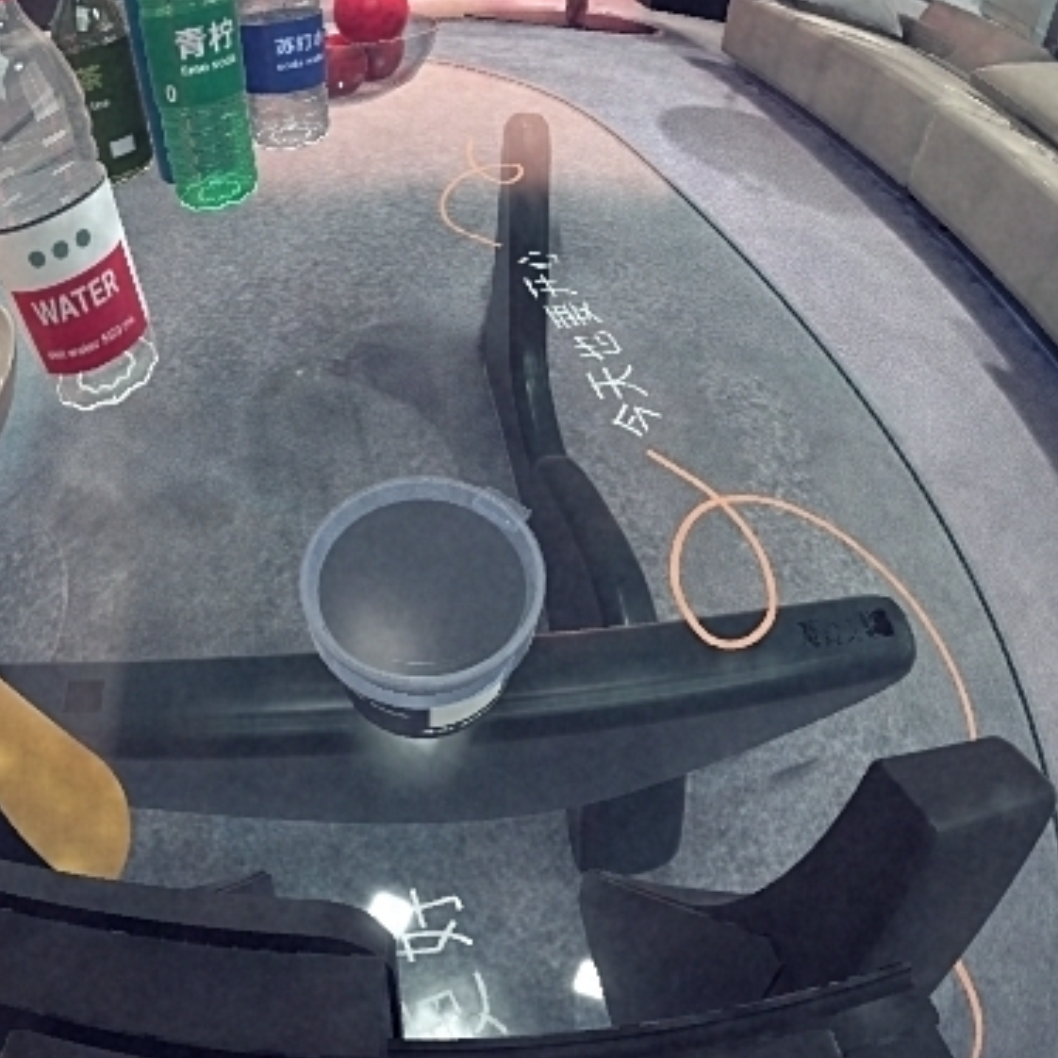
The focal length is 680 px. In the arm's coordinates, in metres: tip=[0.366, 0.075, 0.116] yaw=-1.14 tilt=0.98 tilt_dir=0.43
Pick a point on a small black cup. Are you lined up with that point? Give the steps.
Small black cup: at (434, 553)
Going straight down, the gripper lands at: (428, 905)
Gap right in the picture ~ 0.002 m
Gap up in the picture ~ 0.090 m
Picture right, in the arm's axes = (cos(yaw), sin(yaw)) = (cos(-1.14), sin(-1.14)) = (0.418, -0.909)
Picture up, in the arm's axes = (-sin(yaw), cos(yaw)) = (0.909, 0.418)
Move = gap right * picture right + gap up * picture up = 0.002 * (0.418, -0.909) + 0.090 * (0.909, 0.418) = (0.083, 0.036) m
Goal = tip + move = (0.366, 0.075) + (0.083, 0.036) = (0.449, 0.111) m
Distance to move = sqrt(0.083**2 + 0.036**2) = 0.090 m
Lined up (within 0.02 m)? 0.090 >= 0.02, so no
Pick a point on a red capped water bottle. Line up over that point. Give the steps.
Red capped water bottle: at (97, 338)
Going straight down, the gripper lands at: (428, 905)
Gap right in the picture ~ -0.150 m
Gap up in the picture ~ 0.217 m
Picture right, in the arm's axes = (cos(yaw), sin(yaw)) = (cos(-1.14), sin(-1.14)) = (0.418, -0.909)
Picture up, in the arm's axes = (-sin(yaw), cos(yaw)) = (0.909, 0.418)
Move = gap right * picture right + gap up * picture up = -0.150 * (0.418, -0.909) + 0.217 * (0.909, 0.418) = (0.135, 0.227) m
Goal = tip + move = (0.366, 0.075) + (0.135, 0.227) = (0.501, 0.302) m
Distance to move = sqrt(0.135**2 + 0.227**2) = 0.264 m
Lined up before moving (within 0.02 m)? 0.264 >= 0.02, so no
